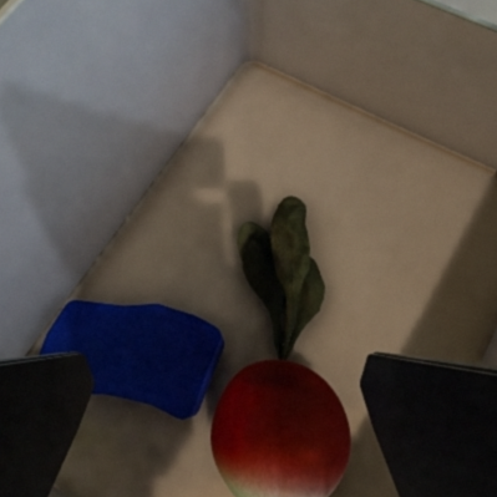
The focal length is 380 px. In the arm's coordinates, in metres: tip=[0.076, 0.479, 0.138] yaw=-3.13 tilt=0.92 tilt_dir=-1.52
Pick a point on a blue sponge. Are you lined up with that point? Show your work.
Blue sponge: at (165, 369)
Going straight down, the gripper lands at: (244, 385)
Gap right in the picture ≈ -0.051 m
Gap up in the picture ≈ 0.012 m
Picture right, in the arm's axes = (cos(yaw), sin(yaw)) = (cos(-3.13), sin(-3.13)) = (-1.000, -0.012)
Picture up, in the arm's axes = (-sin(yaw), cos(yaw)) = (0.012, -1.000)
Move = gap right × picture right + gap up × picture up = -0.051 × (-1.000, -0.012) + 0.012 × (0.012, -1.000) = (0.051, -0.011) m
New position = tip + move = (0.076, 0.479) + (0.051, -0.011) = (0.127, 0.468) m
Distance to move = √(0.051² + (-0.011)²) = 0.052 m
Lined up (within 0.02 m)? 0.052 ≥ 0.02, so no
